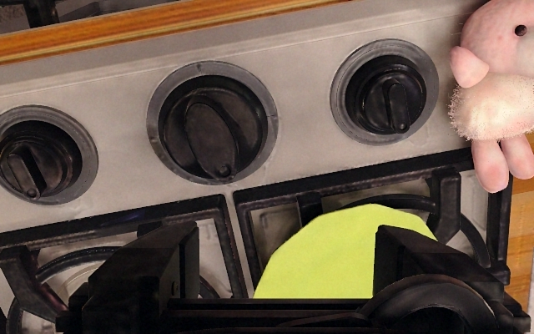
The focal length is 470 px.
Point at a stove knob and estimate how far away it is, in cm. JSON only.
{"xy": [47, 163], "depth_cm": 20.2}
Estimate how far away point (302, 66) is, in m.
0.207
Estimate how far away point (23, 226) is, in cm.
23.1
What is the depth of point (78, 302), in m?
0.102
